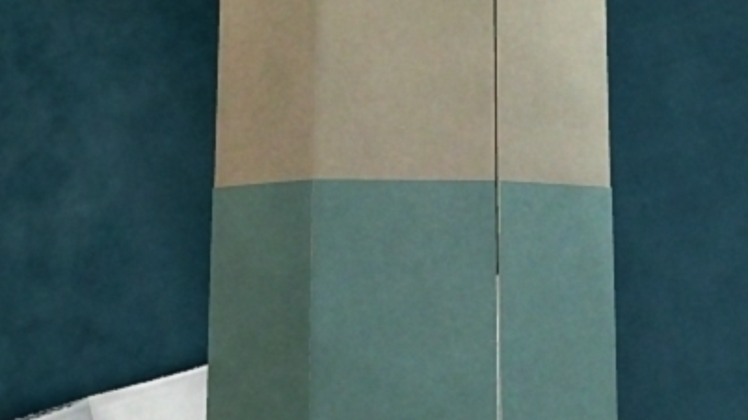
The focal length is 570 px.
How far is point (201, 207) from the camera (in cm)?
18.8
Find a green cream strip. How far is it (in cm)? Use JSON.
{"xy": [341, 36], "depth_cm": 8.7}
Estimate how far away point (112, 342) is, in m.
0.184
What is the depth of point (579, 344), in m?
0.090
